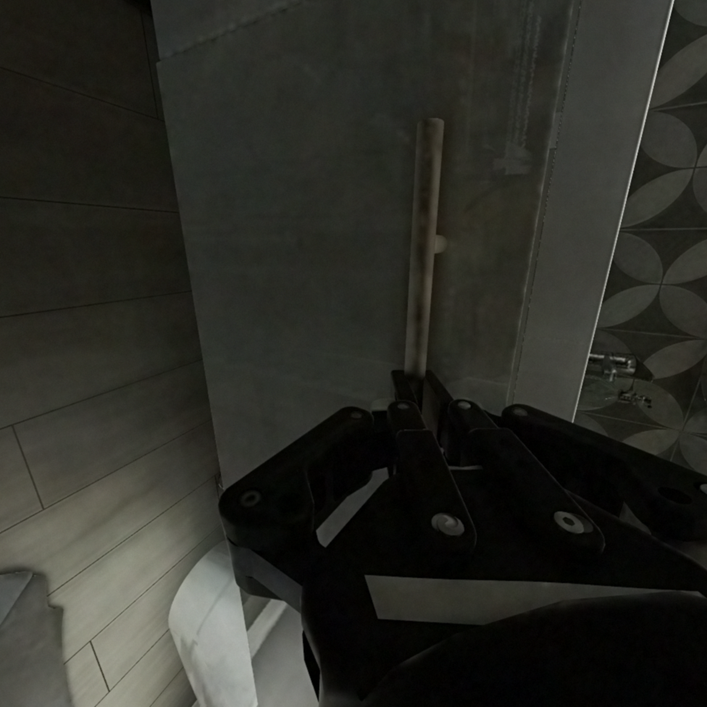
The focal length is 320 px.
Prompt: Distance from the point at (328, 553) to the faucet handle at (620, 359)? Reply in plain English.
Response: About 0.874 m.

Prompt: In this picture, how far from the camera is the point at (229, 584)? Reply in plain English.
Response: Roughly 0.958 m from the viewpoint.

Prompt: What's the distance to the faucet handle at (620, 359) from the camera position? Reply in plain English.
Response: Around 0.711 m.

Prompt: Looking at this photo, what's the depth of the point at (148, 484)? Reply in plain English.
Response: The camera is 0.852 m from the point at (148, 484).

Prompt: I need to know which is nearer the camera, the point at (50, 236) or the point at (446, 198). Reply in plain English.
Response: The point at (446, 198) is nearer.

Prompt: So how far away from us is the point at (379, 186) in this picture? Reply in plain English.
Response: 0.164 m from the camera.

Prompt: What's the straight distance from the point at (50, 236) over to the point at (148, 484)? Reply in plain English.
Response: That's roughly 0.618 m.

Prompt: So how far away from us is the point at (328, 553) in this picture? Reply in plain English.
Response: 0.068 m from the camera.

